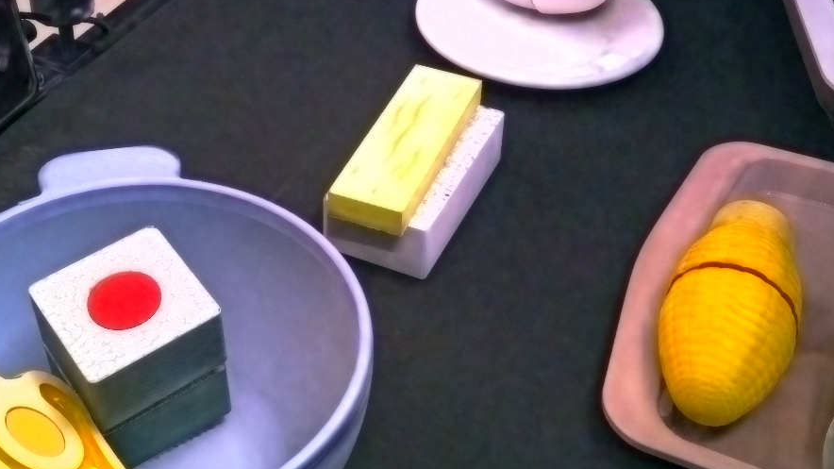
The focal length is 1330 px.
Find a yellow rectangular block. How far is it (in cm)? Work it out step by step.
Position in the image: (427, 128)
Opposite edges: (371, 128), (440, 169)
Size in pixels = √((440 − 371)² + (169 − 128)²) = 80 px
Physical size ≈ 2.6 cm
Depth = focal length × physical size / size in pixels = 1330 × 2.6 / 80 = 43.2 cm
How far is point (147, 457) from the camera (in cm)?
35.5
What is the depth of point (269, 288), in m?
0.380
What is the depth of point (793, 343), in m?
0.373
